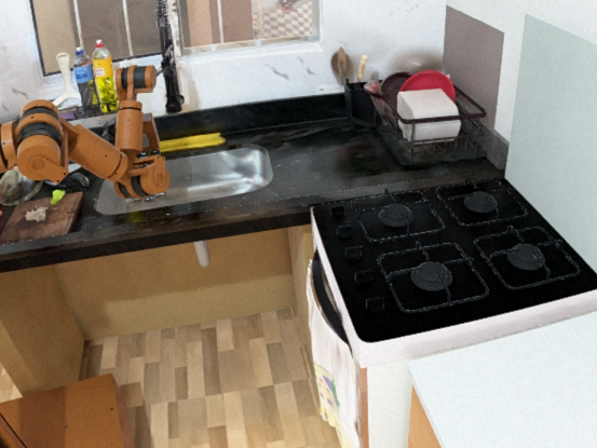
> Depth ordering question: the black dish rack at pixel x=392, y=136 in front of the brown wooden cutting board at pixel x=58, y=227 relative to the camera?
No
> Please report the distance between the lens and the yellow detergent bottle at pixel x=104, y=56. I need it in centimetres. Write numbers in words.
One hundred fifty-nine centimetres
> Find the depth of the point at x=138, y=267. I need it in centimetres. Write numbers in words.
Two hundred nineteen centimetres
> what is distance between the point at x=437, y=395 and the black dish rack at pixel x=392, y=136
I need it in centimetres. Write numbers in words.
One hundred ten centimetres
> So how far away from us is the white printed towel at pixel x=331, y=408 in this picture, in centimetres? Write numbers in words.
One hundred thirty-nine centimetres
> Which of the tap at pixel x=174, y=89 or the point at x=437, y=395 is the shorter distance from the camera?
The point at x=437, y=395
